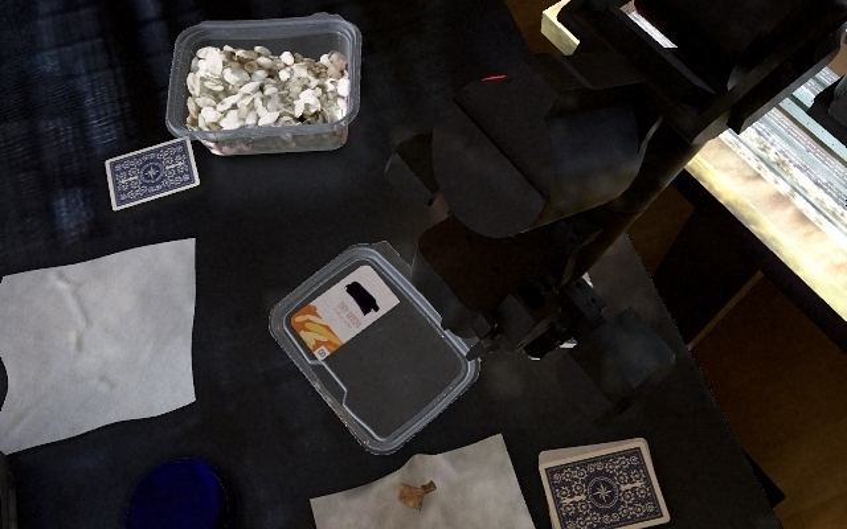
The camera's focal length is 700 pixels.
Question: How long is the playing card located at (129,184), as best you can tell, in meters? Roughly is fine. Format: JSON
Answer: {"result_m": 0.09}

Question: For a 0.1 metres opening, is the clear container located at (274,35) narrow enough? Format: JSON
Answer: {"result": false}

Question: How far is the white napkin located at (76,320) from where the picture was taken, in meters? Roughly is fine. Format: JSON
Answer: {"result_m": 0.64}

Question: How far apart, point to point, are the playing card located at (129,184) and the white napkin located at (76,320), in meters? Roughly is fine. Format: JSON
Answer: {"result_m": 0.15}

